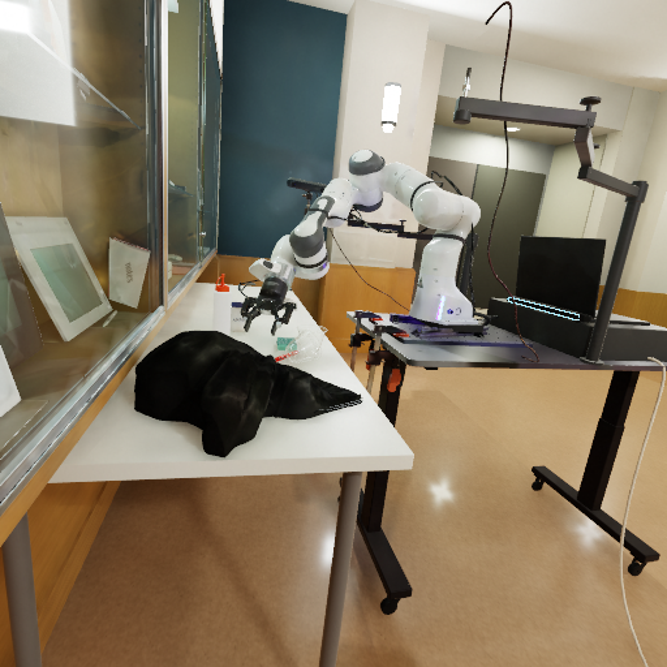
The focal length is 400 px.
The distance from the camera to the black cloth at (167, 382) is 0.72 metres.
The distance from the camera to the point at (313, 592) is 1.32 metres.
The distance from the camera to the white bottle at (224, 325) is 1.24 metres.
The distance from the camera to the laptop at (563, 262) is 1.30 metres.
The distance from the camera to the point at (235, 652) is 1.12 metres.
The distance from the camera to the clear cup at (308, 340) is 1.11 metres.
